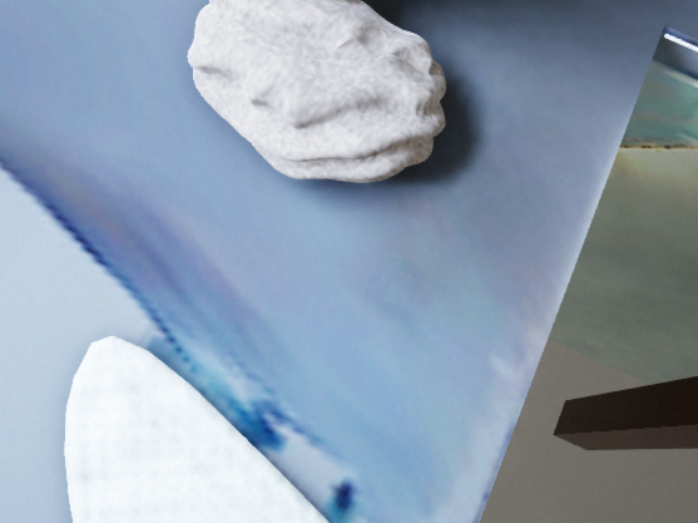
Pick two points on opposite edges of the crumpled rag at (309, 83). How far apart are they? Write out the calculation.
Actual span ≈ 8.9 cm
Endpoints: (257, 150), (370, 7)
Span in pixels = sqrt((370 - 257)^2 + (150 - 7)^2) = 182 px
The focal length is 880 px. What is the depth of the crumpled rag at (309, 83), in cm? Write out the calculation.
Depth = focal length * actual span / span in pixels = 880 * 8.9 / 182 = 43.0 cm
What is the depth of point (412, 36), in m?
0.43
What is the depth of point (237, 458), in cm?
40.0
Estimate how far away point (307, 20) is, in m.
0.42
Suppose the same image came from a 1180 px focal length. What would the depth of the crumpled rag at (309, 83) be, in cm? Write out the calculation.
Depth = focal length * actual span / span in pixels = 1180 * 8.9 / 182 = 57.7 cm
